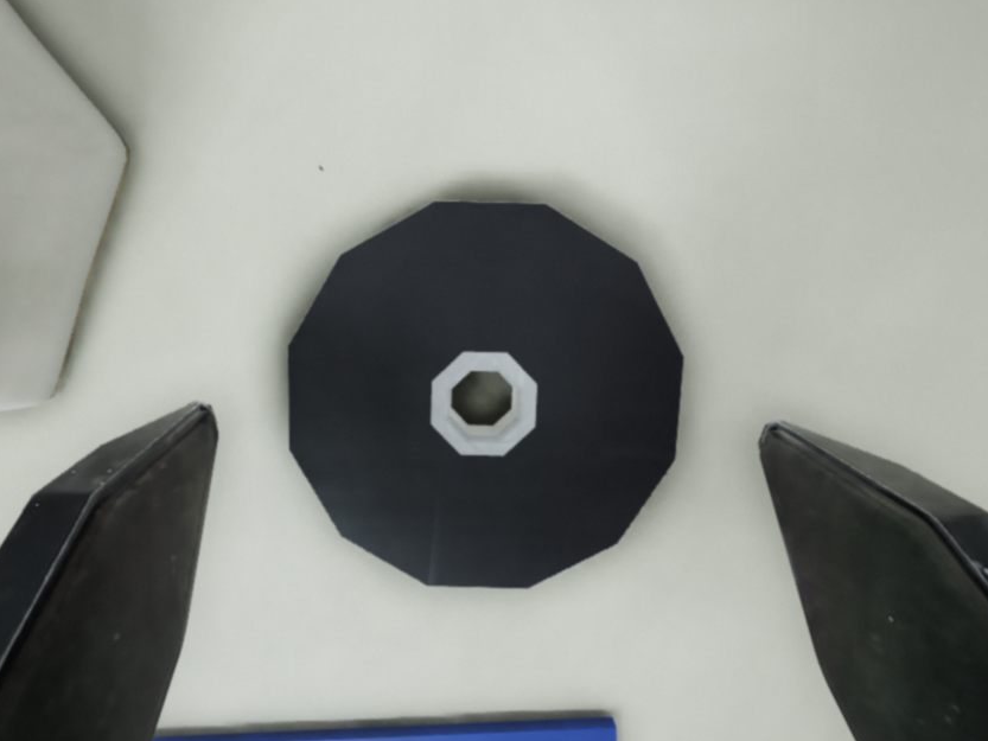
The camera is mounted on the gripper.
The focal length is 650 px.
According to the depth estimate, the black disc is 0.099 metres from the camera.
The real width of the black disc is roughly 0.060 metres.
